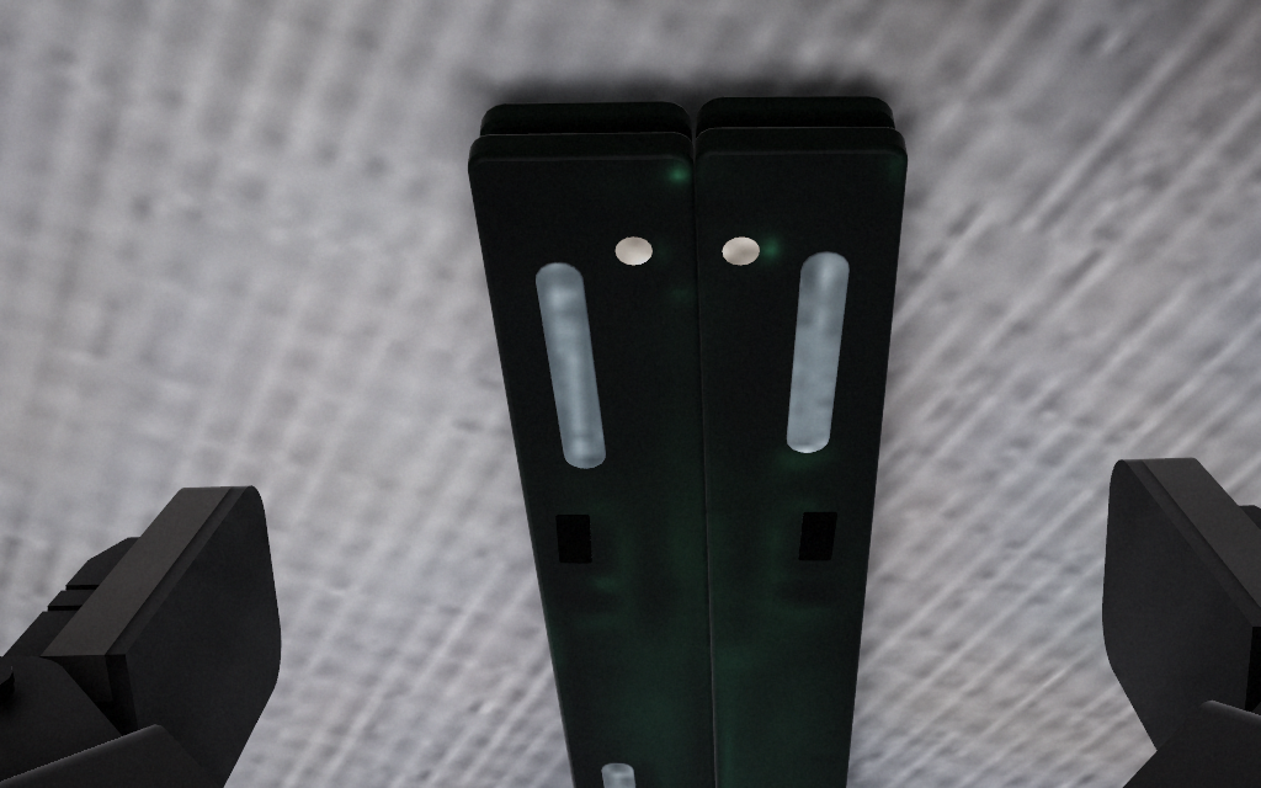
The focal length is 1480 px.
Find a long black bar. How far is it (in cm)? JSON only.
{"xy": [669, 272], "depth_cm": 22.0}
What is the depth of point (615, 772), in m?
0.326
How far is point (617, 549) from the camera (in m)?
0.269
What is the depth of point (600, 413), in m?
0.242
